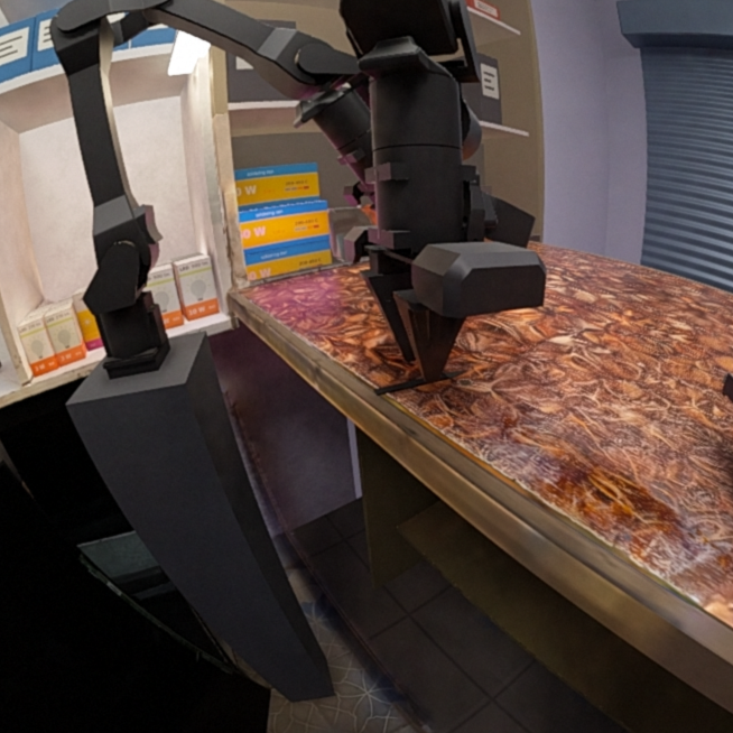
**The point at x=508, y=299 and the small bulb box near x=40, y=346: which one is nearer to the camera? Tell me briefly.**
Looks like the point at x=508, y=299.

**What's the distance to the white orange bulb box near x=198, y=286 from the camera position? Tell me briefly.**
62.0 cm or so.

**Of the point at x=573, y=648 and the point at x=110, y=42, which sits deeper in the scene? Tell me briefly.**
Probably the point at x=573, y=648.

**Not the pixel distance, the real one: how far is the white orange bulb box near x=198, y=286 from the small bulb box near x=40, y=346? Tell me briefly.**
Looks like 31.4 cm.

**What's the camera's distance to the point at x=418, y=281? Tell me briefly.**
Somewhere near 17.9 cm.

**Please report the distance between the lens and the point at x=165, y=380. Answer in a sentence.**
I'd estimate 32.0 cm.

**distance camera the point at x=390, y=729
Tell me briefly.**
71.4 cm or so.

